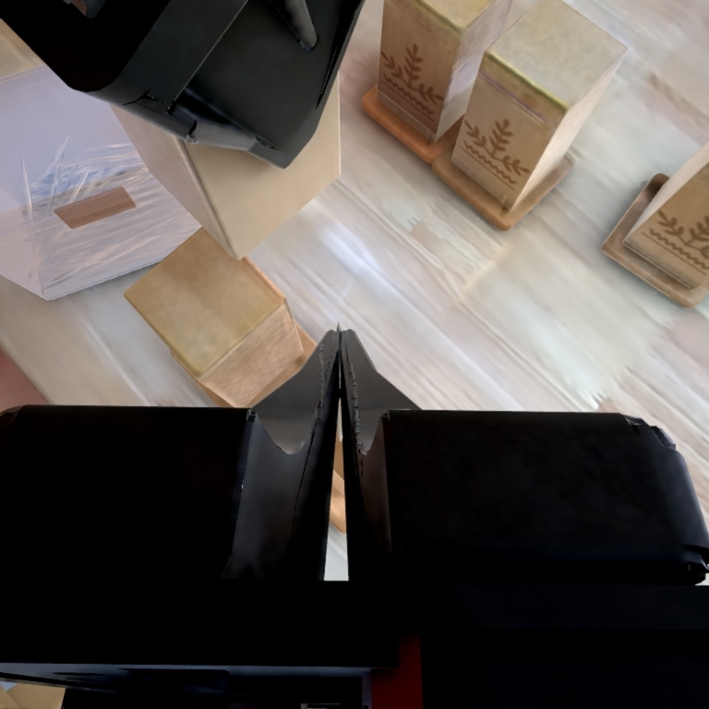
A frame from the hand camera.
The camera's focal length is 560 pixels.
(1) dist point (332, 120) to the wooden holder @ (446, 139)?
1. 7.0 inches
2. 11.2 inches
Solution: 1.
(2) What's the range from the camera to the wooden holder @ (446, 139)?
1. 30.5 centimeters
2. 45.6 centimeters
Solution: 1.
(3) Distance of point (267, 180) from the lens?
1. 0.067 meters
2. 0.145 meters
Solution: 2.
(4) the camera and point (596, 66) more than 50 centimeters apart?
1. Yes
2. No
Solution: 2.
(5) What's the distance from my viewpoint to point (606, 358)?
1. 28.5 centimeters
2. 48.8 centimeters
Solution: 1.
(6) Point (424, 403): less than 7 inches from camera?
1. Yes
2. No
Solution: 2.
